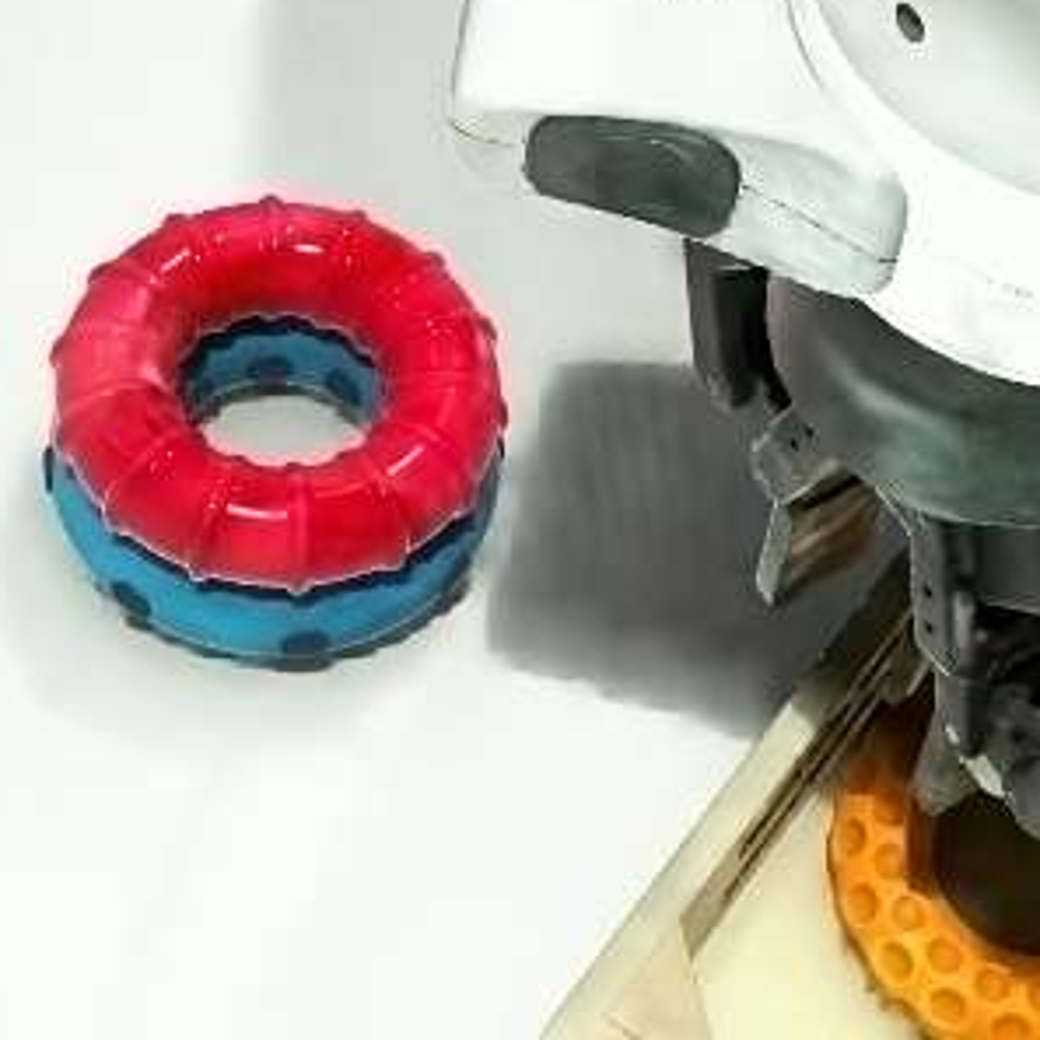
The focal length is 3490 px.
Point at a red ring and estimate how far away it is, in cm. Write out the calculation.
Pixel: (117, 365)
Edges: (105, 516), (451, 274)
Size in the image = √((451 - 105)² + (516 - 274)²) = 422 px
Actual size ≈ 9.1 cm
Distance from the camera = focal length · actual size / size in the image = 3490 · 9.1 / 422 = 75.3 cm
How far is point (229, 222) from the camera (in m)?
0.751
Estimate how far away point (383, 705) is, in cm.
75.1
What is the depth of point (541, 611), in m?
0.773
